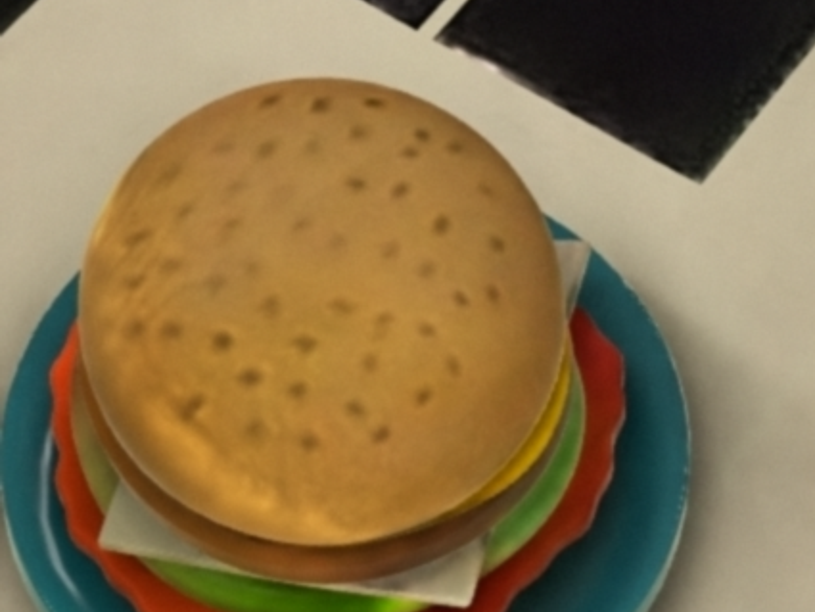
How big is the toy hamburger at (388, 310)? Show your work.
Actual span ≈ 6.5 cm
Endpoints: (79, 310), (565, 310)
Apparent span = 565 − 79 = 486 px
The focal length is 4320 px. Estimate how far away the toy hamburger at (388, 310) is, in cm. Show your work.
Depth = focal length × actual span / apparent span = 4320 × 6.5 / 486 = 57.8 cm
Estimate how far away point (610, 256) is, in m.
0.659
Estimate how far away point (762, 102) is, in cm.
67.7
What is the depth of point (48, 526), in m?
0.612
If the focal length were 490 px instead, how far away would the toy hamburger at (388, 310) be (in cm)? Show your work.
Depth = focal length × actual span / apparent span = 490 × 6.5 / 486 = 6.6 cm
